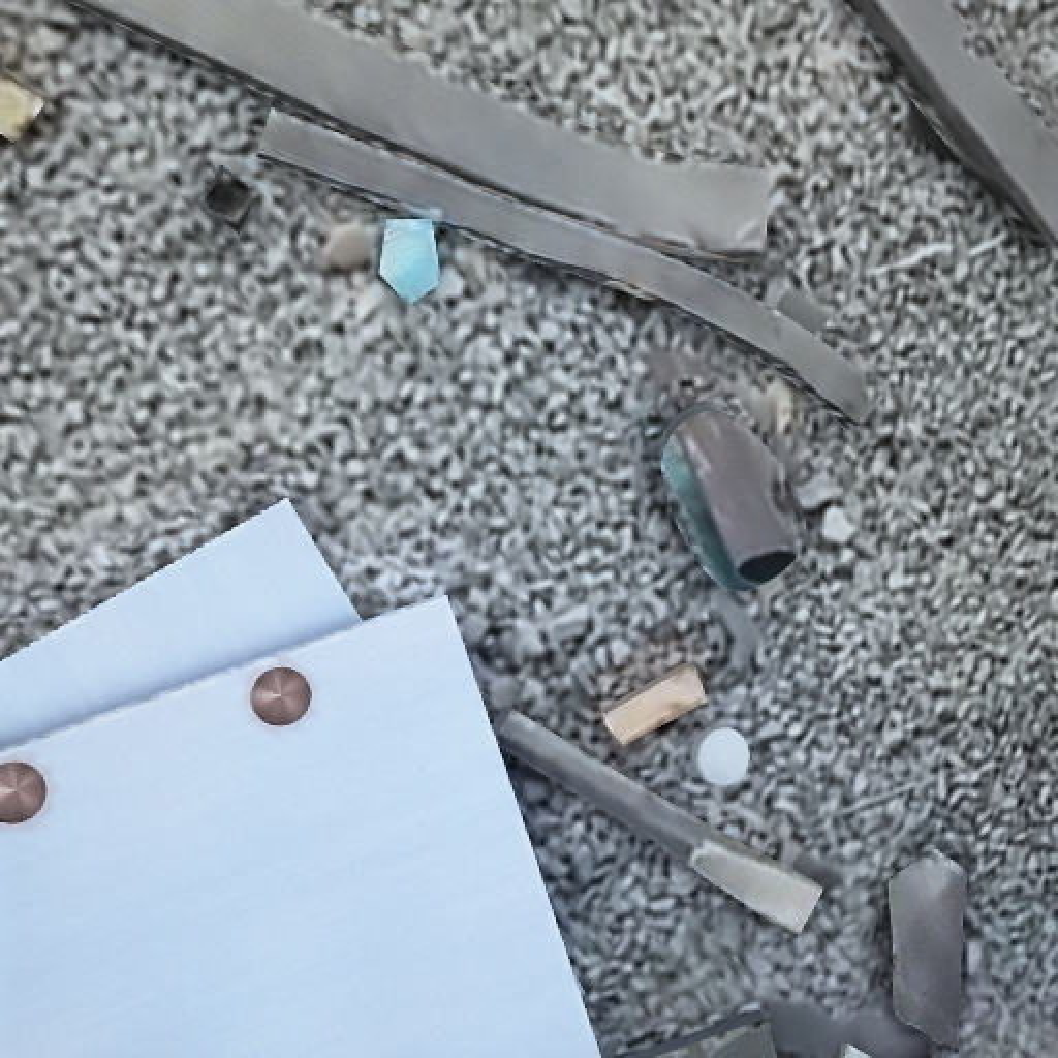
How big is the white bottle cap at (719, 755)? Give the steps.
Real span ~ 3.2 cm
Opposite edges: (698, 734), (740, 776)
Span in the image = sqrt((740 - 698)**2 + (776 - 734)**2) = 59 px
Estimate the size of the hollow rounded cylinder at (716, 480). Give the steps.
Real span ~ 10.2 cm
Opposite edges: (675, 417), (779, 574)
Span in the image = sqrt((779 - 675)**2 + (574 - 417)**2) = 188 px
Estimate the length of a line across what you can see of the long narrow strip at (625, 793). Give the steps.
Real span ~ 20.8 cm
Opposite edges: (499, 712), (810, 913)
Span in the image = sqrt((810 - 499)**2 + (913 - 712)**2) = 370 px
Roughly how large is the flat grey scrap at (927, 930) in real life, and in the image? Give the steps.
Real span ~ 10.4 cm
Opposite edges: (927, 851), (927, 1035)
Span in the image = 1035 - 851 = 184 px
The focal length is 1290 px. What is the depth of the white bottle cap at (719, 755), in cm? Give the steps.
Distance from the camera = focal length * real span / span in the image = 1290 * 3.2 / 59 = 70.0 cm
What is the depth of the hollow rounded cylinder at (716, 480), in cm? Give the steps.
Distance from the camera = focal length * real span / span in the image = 1290 * 10.2 / 188 = 70.0 cm
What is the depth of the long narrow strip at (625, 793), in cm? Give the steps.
Distance from the camera = focal length * real span / span in the image = 1290 * 20.8 / 370 = 72.5 cm
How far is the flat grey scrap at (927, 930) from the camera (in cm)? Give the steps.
Distance from the camera = focal length * real span / span in the image = 1290 * 10.4 / 184 = 72.9 cm
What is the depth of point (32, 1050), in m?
0.592
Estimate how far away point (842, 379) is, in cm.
71.7
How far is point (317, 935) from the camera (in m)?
0.621
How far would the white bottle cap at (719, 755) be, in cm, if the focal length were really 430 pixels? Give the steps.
Distance from the camera = focal length * real span / span in the image = 430 * 3.2 / 59 = 23.3 cm
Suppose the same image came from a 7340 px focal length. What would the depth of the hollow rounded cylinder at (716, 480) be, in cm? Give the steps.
Distance from the camera = focal length * real span / span in the image = 7340 * 10.2 / 188 = 398.2 cm
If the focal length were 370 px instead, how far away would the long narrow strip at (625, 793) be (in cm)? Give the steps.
Distance from the camera = focal length * real span / span in the image = 370 * 20.8 / 370 = 20.8 cm
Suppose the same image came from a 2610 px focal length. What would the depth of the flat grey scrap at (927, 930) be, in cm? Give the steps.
Distance from the camera = focal length * real span / span in the image = 2610 * 10.4 / 184 = 147.5 cm
